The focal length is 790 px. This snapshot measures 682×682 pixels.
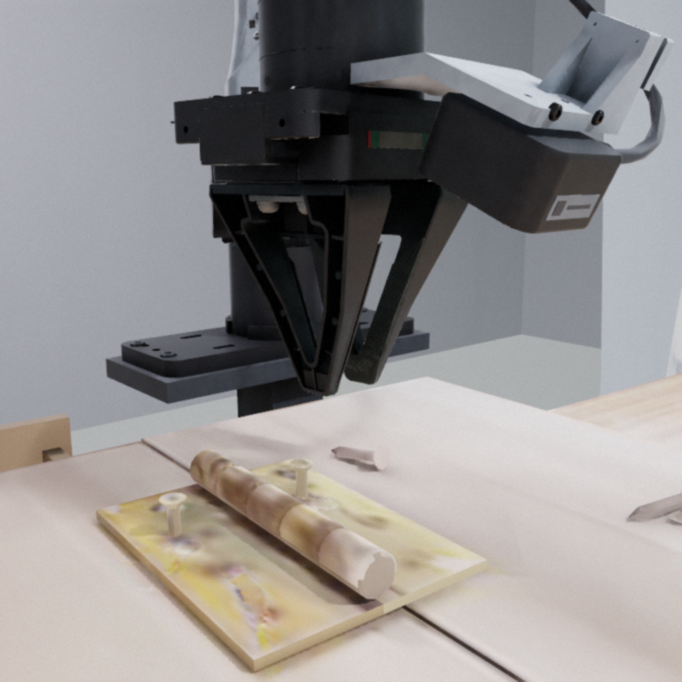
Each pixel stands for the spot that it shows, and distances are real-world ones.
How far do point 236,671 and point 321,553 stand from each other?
4.0 centimetres

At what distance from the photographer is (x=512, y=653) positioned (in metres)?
0.183

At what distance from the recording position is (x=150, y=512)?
253mm

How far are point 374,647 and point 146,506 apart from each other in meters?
0.102

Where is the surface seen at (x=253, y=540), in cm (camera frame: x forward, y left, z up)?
(23.3, 2.6, -5.9)

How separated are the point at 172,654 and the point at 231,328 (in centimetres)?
34.9

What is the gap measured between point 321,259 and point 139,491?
11.0 cm

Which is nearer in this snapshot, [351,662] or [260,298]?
[351,662]

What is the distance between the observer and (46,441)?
0.537 meters

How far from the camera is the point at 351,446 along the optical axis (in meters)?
0.322

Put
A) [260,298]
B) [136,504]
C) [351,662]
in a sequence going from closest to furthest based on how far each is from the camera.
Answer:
[351,662] < [136,504] < [260,298]

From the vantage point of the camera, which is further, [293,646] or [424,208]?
[424,208]

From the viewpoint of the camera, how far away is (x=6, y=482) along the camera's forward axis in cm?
28.7

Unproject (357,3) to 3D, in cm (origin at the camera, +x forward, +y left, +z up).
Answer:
(24.4, -0.5, 10.4)

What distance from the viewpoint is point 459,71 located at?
209 millimetres

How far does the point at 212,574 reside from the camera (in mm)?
214

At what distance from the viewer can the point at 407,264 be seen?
28.2 centimetres

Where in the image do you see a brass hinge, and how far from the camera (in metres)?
[321, 574], 0.213 metres
